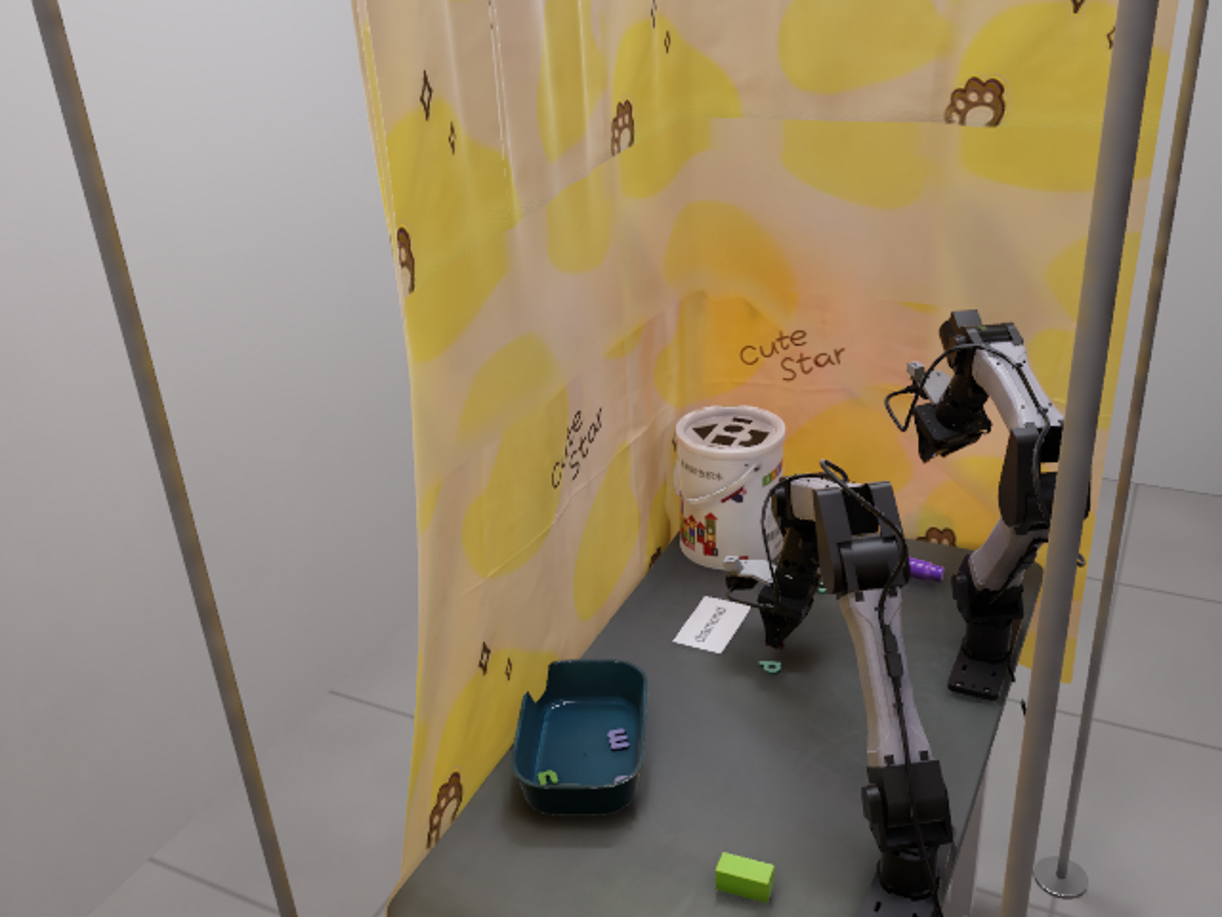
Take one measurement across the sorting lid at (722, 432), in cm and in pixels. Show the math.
True size ≈ 17.7 cm
Edge pixels: (675, 432), (784, 432)
Size in pixels = 784 − 675 = 109 px
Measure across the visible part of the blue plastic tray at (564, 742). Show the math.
True size ≈ 17.1 cm
Edge pixels: (514, 737), (644, 737)
Size in pixels = 644 − 514 = 130 px
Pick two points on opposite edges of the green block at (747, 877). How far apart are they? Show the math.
True size ≈ 6.5 cm
Edge pixels: (716, 870), (772, 884)
Size in pixels = √((772 − 716)² + (884 − 870)²) = 58 px
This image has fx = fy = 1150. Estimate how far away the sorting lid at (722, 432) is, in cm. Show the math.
Depth = focal length × true size ÷ size in pixels = 1150 × 17.7 ÷ 109 = 186.7 cm
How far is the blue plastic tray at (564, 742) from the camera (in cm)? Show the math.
Depth = focal length × true size ÷ size in pixels = 1150 × 17.1 ÷ 130 = 151.3 cm
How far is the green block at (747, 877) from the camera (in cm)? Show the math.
Depth = focal length × true size ÷ size in pixels = 1150 × 6.5 ÷ 58 = 128.9 cm
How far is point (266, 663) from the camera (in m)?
2.68
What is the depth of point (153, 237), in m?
2.20
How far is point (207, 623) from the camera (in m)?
1.10
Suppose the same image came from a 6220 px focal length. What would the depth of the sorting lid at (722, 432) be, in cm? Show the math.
Depth = focal length × true size ÷ size in pixels = 6220 × 17.7 ÷ 109 = 1010.0 cm
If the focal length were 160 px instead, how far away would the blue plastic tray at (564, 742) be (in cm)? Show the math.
Depth = focal length × true size ÷ size in pixels = 160 × 17.1 ÷ 130 = 21.0 cm
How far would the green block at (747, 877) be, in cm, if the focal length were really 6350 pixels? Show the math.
Depth = focal length × true size ÷ size in pixels = 6350 × 6.5 ÷ 58 = 711.6 cm
